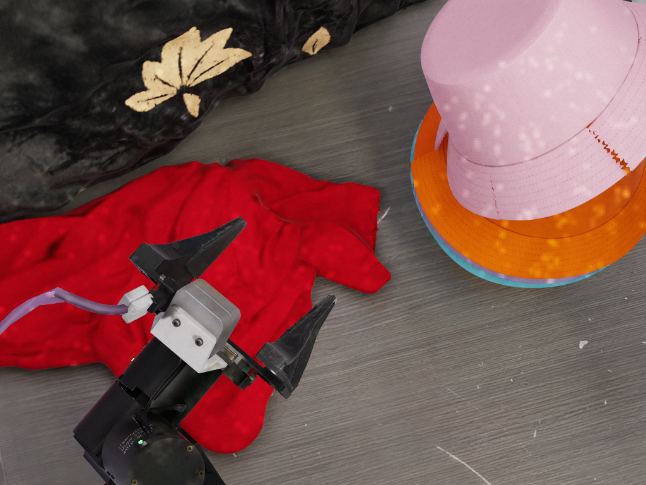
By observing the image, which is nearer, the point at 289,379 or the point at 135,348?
the point at 289,379

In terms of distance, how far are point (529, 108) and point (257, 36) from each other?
0.34 meters

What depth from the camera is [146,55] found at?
1360 millimetres

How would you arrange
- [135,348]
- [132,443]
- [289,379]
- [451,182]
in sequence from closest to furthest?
[132,443] < [289,379] < [451,182] < [135,348]

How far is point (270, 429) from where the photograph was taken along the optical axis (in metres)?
1.43

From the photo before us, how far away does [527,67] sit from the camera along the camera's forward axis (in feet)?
3.75

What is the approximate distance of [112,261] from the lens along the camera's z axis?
1.46 m

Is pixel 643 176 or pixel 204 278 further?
pixel 204 278

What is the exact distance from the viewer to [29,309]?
0.96 metres

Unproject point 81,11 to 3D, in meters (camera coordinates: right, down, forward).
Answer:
(-0.215, -0.206, 1.307)

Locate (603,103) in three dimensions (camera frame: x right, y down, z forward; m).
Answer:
(0.222, -0.110, 1.162)

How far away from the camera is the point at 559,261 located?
4.348ft

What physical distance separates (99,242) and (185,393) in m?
0.43

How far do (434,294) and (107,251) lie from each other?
33.2 cm

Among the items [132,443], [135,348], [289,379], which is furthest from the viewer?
[135,348]

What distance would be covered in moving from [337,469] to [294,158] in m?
0.33

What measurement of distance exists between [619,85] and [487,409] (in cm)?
41.2

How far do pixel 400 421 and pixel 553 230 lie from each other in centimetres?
26.7

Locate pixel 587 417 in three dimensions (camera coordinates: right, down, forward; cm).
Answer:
(26.1, 17.3, 145.0)

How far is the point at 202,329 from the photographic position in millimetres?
983

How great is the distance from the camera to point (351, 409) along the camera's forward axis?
1444mm

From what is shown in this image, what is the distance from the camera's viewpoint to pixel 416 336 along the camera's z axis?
1472mm

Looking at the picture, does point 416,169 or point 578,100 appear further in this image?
point 416,169
